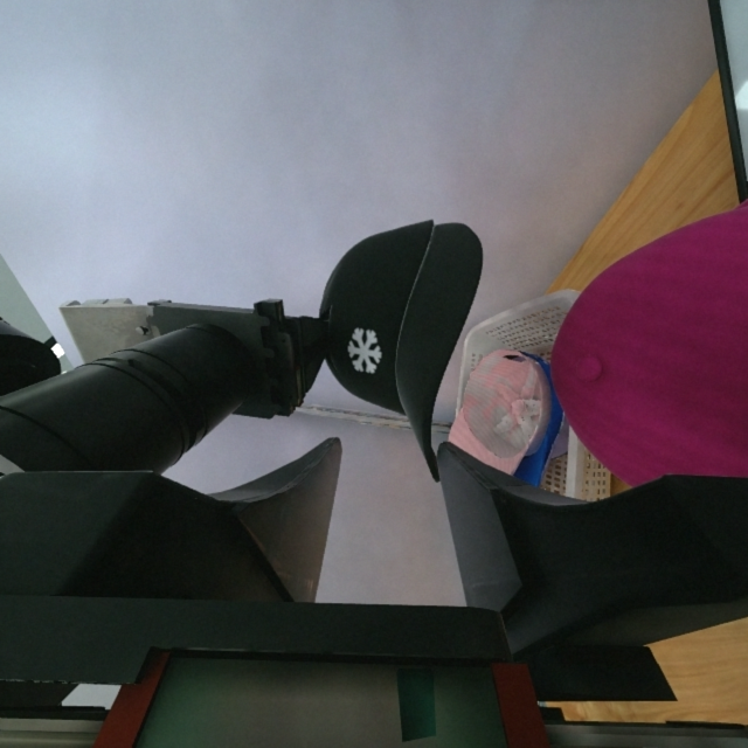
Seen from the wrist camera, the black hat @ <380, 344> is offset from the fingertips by 4mm to the left.
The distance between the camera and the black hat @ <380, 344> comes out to 201mm.
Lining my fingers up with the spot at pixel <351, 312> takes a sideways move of 26mm to the left.
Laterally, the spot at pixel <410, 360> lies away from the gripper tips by 14mm to the right.
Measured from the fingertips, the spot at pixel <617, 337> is 125mm away.
